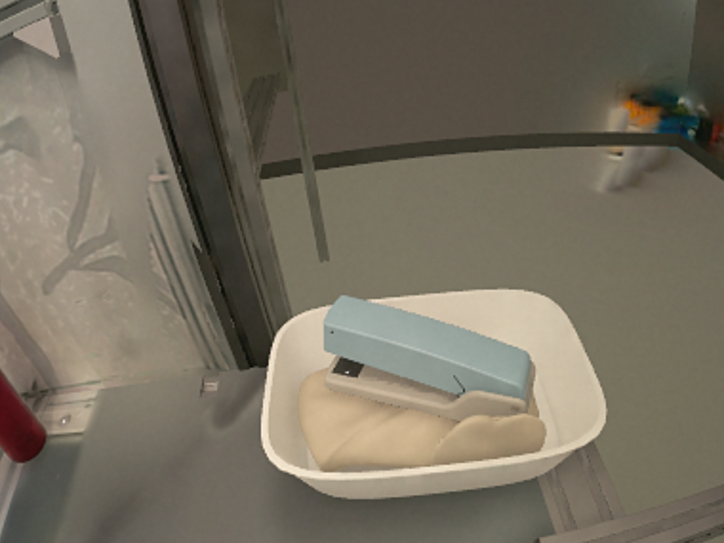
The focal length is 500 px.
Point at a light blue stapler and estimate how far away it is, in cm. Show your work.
Location: (446, 357)
Edges: (324, 339), (531, 390)
Apparent size = sqrt((531 - 324)^2 + (390 - 339)^2) = 213 px
Actual size ≈ 14.1 cm
Depth = focal length * actual size / apparent size = 500 * 14.1 / 213 = 33.1 cm
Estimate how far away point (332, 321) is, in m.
0.330
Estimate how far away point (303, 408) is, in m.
0.373
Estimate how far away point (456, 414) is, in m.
0.333
